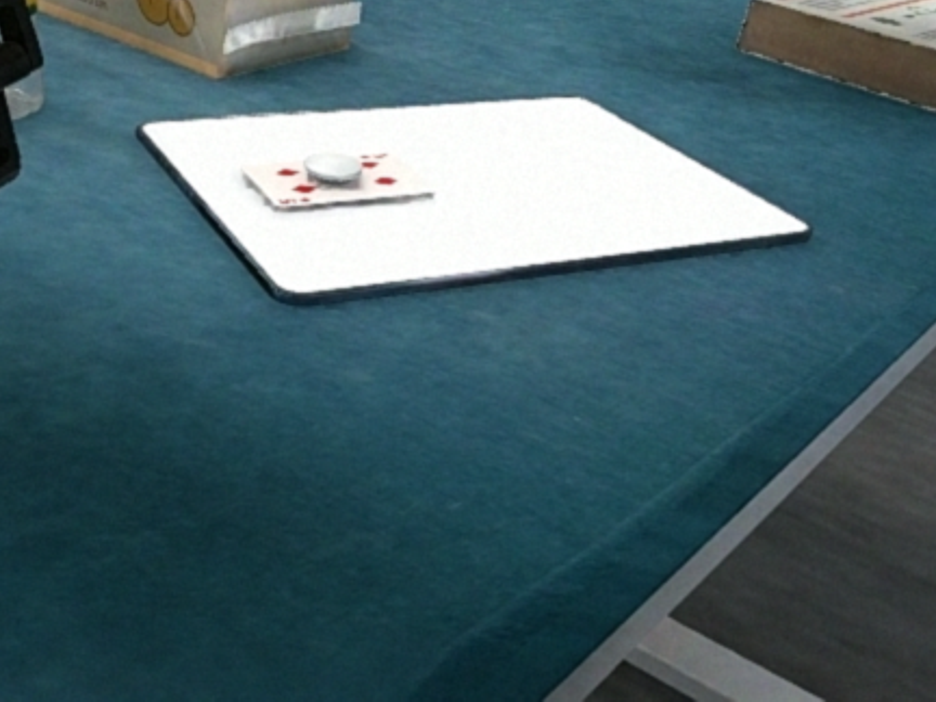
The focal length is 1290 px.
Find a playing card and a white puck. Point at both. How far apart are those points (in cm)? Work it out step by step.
Playing card: at (284, 180), depth ≈ 63.1 cm
White puck: at (328, 163), depth ≈ 62.9 cm
Difference in the image plane ≈ 2.3 cm
Depth difference = 63.1 - 62.9 = 0.2 cm
Total distance = √(difference in the image plane² + depth difference²) = √(2.3² + 0.2²) = 2.3 cm
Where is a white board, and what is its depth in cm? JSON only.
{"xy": [568, 174], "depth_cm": 69.1}
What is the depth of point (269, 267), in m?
0.551
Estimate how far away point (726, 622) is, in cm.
149.4
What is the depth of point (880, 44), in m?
0.909
